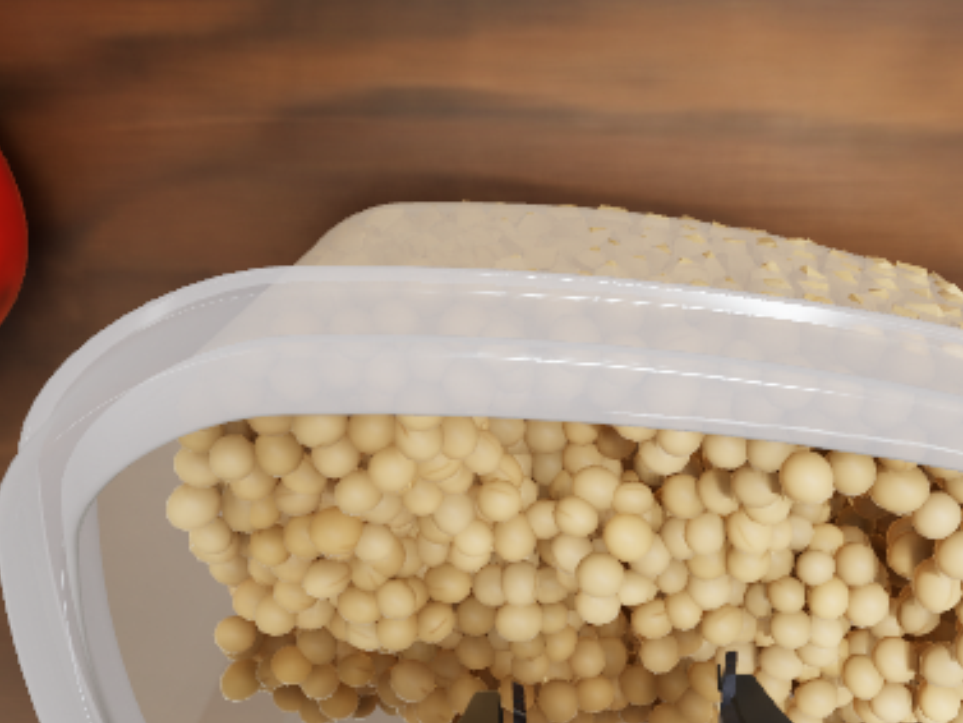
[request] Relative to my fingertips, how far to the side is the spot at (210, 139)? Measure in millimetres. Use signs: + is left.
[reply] 66
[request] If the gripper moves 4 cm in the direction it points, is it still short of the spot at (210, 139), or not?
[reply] Yes.
